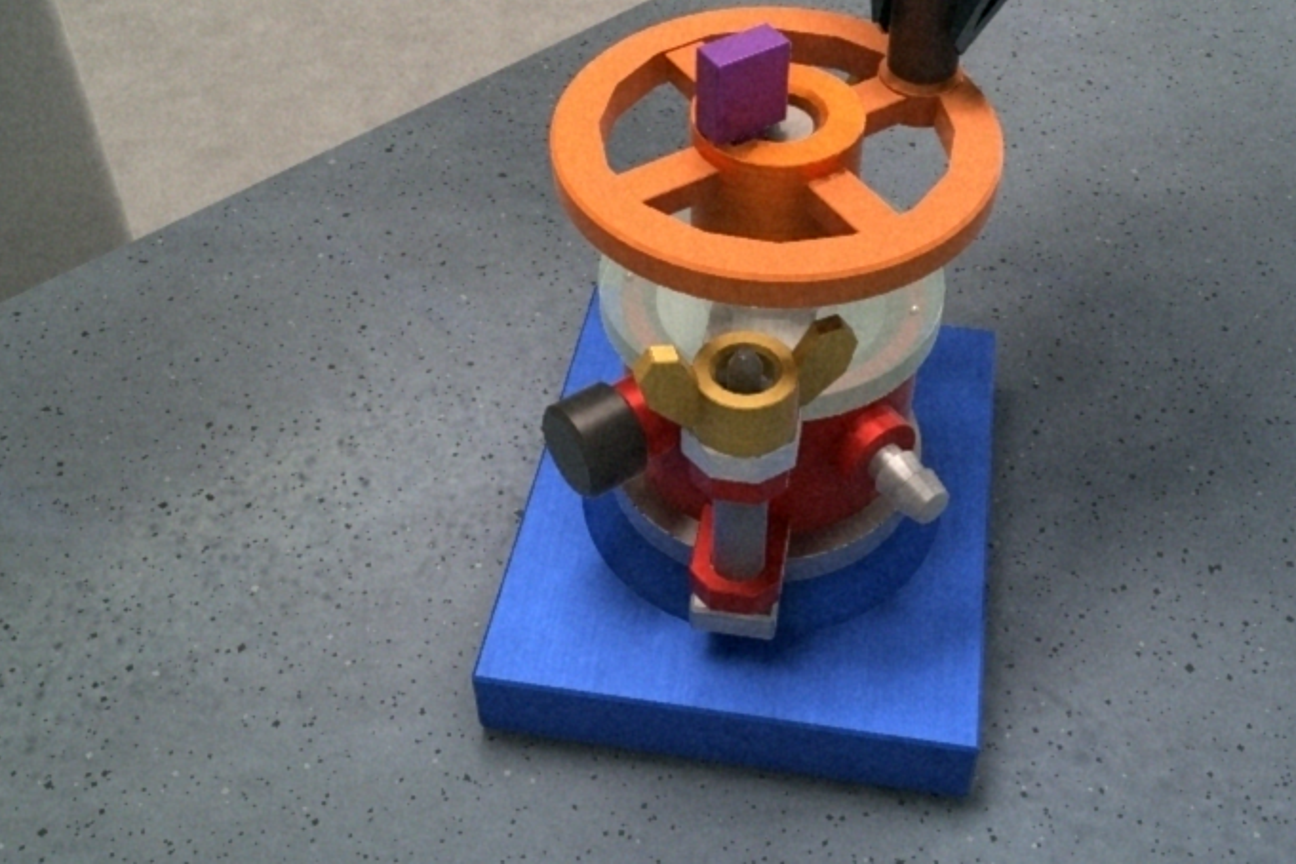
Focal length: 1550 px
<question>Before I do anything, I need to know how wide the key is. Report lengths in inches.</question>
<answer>0.8</answer>
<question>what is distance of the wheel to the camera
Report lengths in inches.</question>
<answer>12.5</answer>
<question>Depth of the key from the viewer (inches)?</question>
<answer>12.2</answer>
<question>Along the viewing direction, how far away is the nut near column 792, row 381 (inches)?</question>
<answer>12.2</answer>
